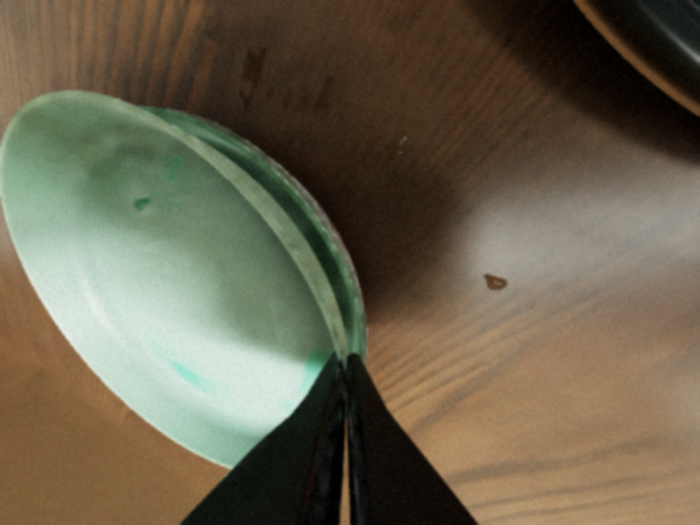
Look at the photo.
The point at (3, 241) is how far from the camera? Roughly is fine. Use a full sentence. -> The point at (3, 241) lies at roughly 9 inches from the camera.
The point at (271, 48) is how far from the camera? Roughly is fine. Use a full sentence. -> The point at (271, 48) lies at roughly 4 inches from the camera.
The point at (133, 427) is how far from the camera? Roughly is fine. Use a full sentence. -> The point at (133, 427) lies at roughly 12 inches from the camera.
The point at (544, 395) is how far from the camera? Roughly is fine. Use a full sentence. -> The point at (544, 395) lies at roughly 4 inches from the camera.
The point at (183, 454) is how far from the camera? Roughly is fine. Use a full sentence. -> The point at (183, 454) lies at roughly 11 inches from the camera.
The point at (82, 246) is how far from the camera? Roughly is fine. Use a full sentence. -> The point at (82, 246) lies at roughly 5 inches from the camera.
